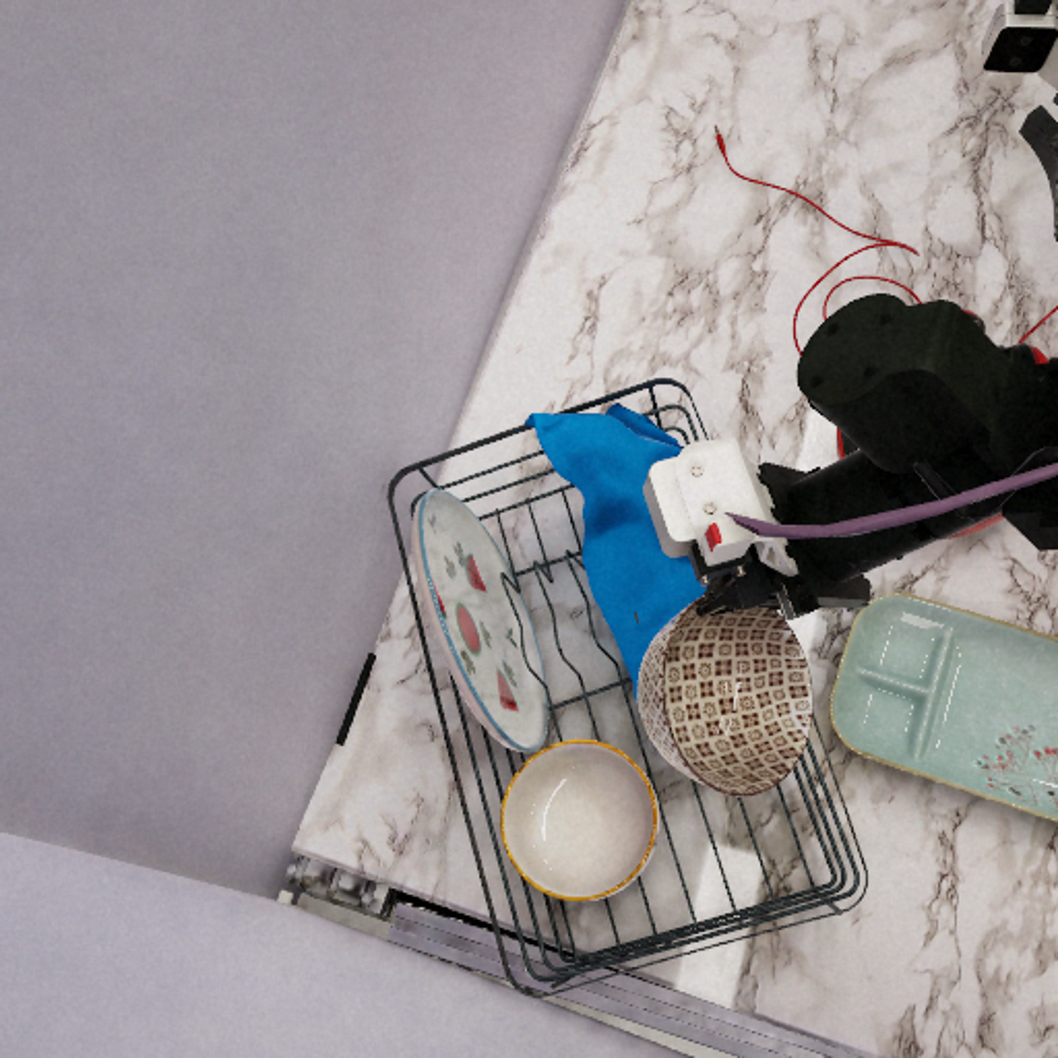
Prompt: narrower than 5 cm, the white bowl at pixel 552,835?
Response: nope

Prompt: At what distance from the camera does the white bowl at pixel 552,835 appear? Roughly is fine.
Response: 88 cm

